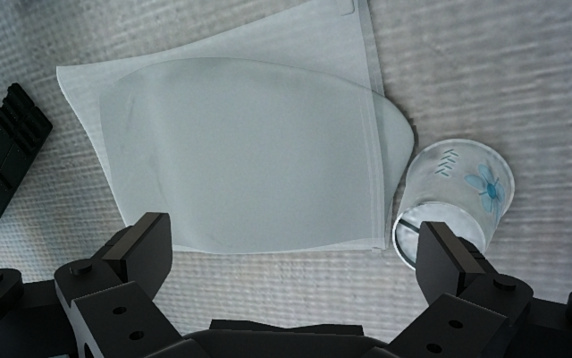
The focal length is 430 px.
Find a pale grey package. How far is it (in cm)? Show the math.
Position in the image: (228, 150)
Endpoints: (212, 35), (252, 254)
Apparent span = √((252 - 212)² + (254 - 35)²) = 223 px
Real span ≈ 17.0 cm
Distance = focal length · real span / apparent span = 430 · 17.0 / 223 = 32.8 cm
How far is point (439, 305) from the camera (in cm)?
8.3
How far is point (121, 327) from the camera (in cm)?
7.5
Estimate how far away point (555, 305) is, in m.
0.101
